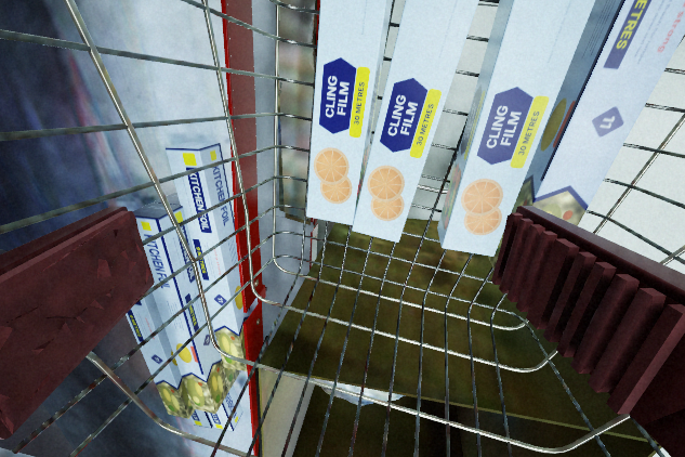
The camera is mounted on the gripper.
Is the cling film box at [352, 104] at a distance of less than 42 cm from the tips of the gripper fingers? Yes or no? yes
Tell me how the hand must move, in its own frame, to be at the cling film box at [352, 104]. right by 2.1 cm, up by 3.3 cm and forward by 17.2 cm
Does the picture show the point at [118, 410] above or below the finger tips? below
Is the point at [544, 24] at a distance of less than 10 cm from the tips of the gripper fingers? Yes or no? no
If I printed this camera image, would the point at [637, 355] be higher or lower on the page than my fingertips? lower
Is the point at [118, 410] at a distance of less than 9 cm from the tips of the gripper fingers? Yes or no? no
